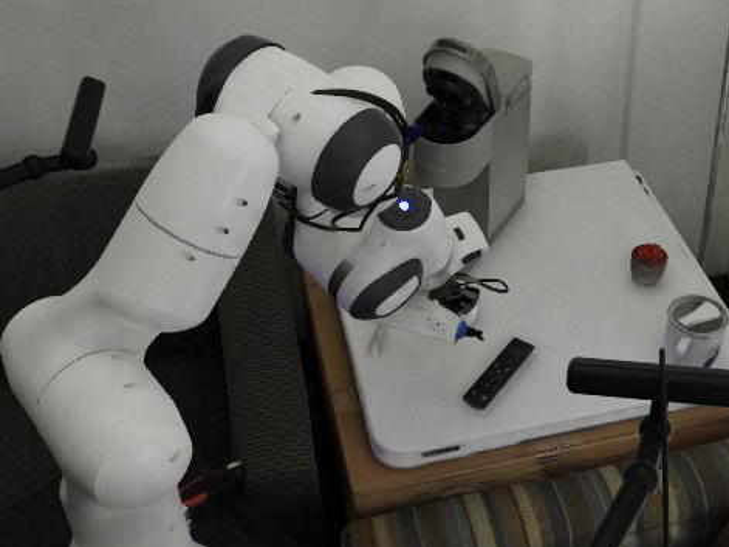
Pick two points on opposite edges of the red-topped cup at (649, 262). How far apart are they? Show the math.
True size ≈ 7.8 cm
Opposite edges: (649, 243), (649, 289)
Apparent size = 289 − 243 = 46 px
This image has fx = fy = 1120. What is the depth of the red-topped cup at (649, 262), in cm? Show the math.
Depth = focal length × true size ÷ apparent size = 1120 × 7.8 ÷ 46 = 189.9 cm
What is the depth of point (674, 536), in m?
1.621
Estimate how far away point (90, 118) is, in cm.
144.4
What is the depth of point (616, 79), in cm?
230.1
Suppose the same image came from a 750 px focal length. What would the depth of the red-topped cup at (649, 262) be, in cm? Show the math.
Depth = focal length × true size ÷ apparent size = 750 × 7.8 ÷ 46 = 127.2 cm
